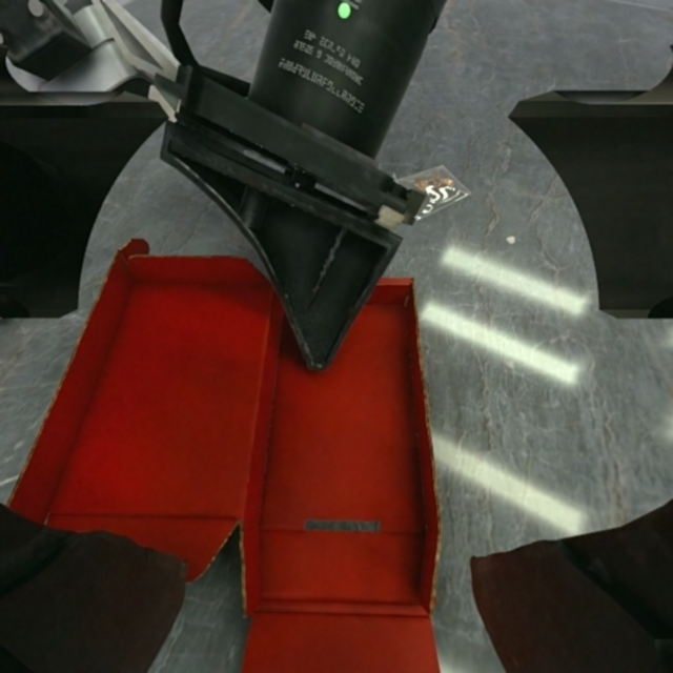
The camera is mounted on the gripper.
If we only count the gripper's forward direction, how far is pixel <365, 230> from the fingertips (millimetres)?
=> approximately 32 millimetres
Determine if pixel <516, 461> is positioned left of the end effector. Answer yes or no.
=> no
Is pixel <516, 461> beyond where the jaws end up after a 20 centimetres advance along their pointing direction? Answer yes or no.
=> no
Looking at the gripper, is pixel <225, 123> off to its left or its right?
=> left
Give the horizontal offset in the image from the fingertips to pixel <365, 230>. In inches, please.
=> 0.5 inches to the right
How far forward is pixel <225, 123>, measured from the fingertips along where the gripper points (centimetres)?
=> approximately 1.1 centimetres
